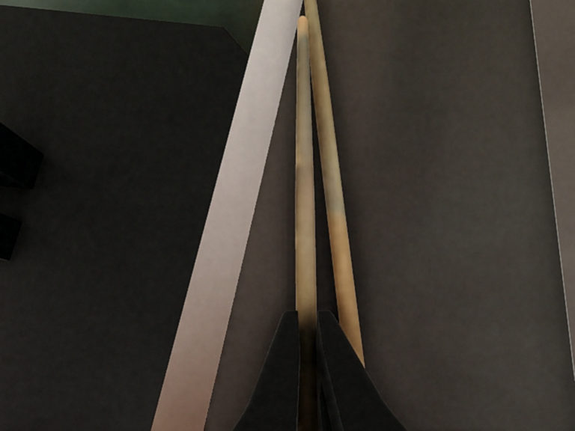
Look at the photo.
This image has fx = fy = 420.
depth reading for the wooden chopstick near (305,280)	10.3 cm
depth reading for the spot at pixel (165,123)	56.5 cm
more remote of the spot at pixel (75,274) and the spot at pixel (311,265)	the spot at pixel (75,274)
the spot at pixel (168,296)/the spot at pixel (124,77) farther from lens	the spot at pixel (124,77)
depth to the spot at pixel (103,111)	57.2 cm
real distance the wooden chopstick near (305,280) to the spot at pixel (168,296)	43.0 cm
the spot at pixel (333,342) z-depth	8.2 cm
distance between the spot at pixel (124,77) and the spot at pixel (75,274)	27.8 cm
